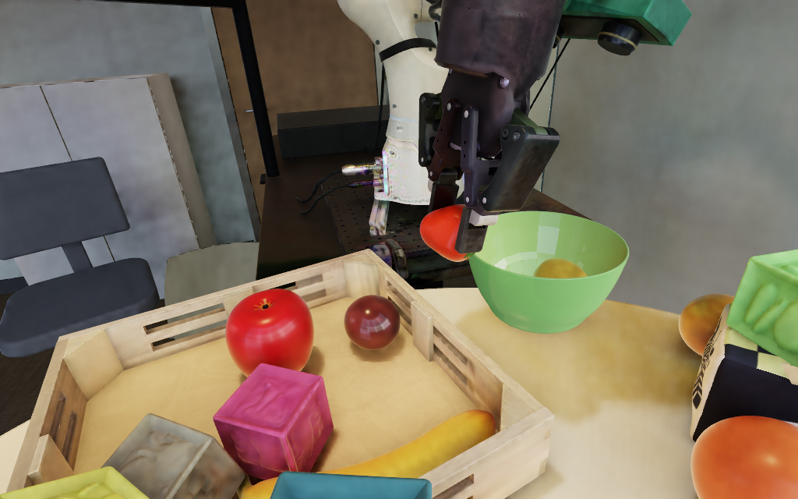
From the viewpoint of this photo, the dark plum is 0.365 meters away.
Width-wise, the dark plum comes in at 0.052 meters.
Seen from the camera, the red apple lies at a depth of 0.331 meters.
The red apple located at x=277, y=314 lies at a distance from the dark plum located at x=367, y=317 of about 0.078 meters.
